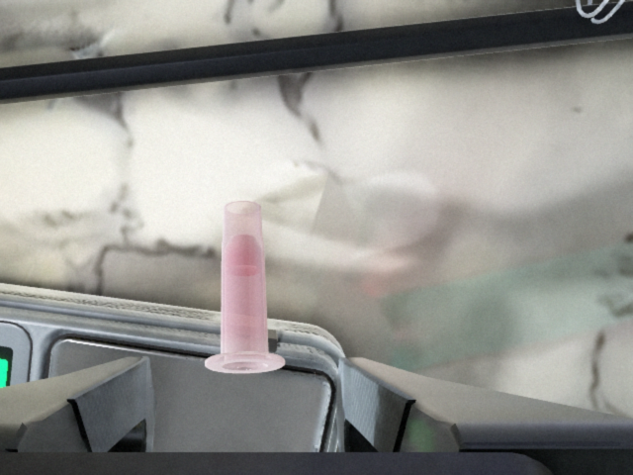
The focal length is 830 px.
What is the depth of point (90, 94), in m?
0.163
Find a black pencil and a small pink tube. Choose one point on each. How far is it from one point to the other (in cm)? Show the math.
Black pencil: at (497, 33), depth ≈ 15.8 cm
Small pink tube: at (244, 238), depth ≈ 16.4 cm
Offset in the image plane ≈ 6.2 cm
Depth offset = 16.4 − 15.8 = 0.6 cm
Total distance = √(offset in the image plane² + depth offset²) = √(6.2² + 0.6²) = 6.2 cm
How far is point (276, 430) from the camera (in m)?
0.171
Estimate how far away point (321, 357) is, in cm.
16.8
